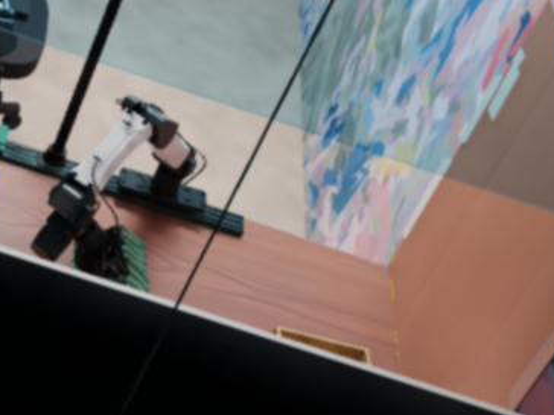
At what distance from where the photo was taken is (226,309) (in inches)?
128.28

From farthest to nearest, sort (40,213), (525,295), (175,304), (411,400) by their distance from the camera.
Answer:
(40,213), (525,295), (411,400), (175,304)

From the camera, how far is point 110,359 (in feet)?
8.639

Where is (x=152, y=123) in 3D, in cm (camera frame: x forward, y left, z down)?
(299.2, 23.8, -16.1)

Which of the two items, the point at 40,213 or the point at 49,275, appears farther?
the point at 40,213

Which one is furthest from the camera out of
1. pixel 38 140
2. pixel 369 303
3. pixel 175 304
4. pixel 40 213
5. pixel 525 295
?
pixel 38 140

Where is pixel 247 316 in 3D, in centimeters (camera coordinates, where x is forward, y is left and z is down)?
(326.8, 6.2, 22.9)

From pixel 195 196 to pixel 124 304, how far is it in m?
0.903

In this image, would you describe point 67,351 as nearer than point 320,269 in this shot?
Yes

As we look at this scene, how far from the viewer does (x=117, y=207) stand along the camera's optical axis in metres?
3.375

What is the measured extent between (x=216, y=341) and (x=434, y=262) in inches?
34.60

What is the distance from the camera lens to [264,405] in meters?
2.697

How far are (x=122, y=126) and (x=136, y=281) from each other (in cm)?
34.7

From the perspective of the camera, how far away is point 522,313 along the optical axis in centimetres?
286.2

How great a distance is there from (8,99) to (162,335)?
244.1 cm

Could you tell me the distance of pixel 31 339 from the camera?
8.550ft

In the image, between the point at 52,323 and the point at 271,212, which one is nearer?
the point at 52,323

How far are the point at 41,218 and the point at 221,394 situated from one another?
0.745 meters

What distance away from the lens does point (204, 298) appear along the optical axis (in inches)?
128.20

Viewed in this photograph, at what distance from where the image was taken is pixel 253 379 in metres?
2.661

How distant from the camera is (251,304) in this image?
10.847ft

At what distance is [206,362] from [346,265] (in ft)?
3.191

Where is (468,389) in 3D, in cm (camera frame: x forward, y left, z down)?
(298.3, -36.2, 34.6)
